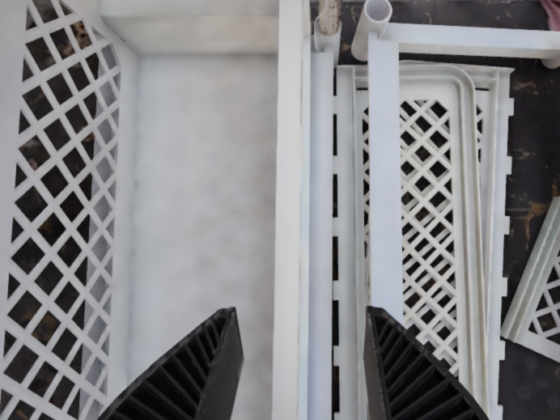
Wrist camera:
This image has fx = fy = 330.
Input: please estimate depth for the white lattice panel located at column 473, row 345
Report lengths in centimeters. No need to be exact.
Output: 24 centimeters.
Input: Now determine: the surface at column 219, row 401 or the surface at column 210, row 99, which is farther from the camera?
Output: The surface at column 210, row 99.
Input: Tell me the distance from the viewpoint to the surface at column 405, row 208. Report lengths in centimeters. No need to be exact.
Output: 27 centimeters.
